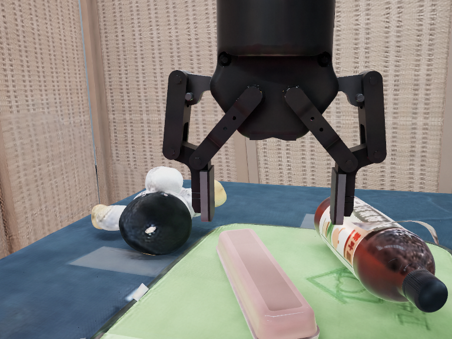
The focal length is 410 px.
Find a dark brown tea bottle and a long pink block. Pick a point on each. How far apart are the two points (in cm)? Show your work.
Dark brown tea bottle: pixel (372, 241), depth ≈ 34.7 cm
Long pink block: pixel (263, 275), depth ≈ 35.4 cm
Gap across the image ≈ 9.7 cm
Depth gap = 35.4 − 34.7 = 0.7 cm
Distance = √(gap across the image² + depth gap²) = √(9.7² + 0.7²) = 9.7 cm
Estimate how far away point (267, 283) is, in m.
0.340
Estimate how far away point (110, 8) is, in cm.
119.1
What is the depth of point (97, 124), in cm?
125.0
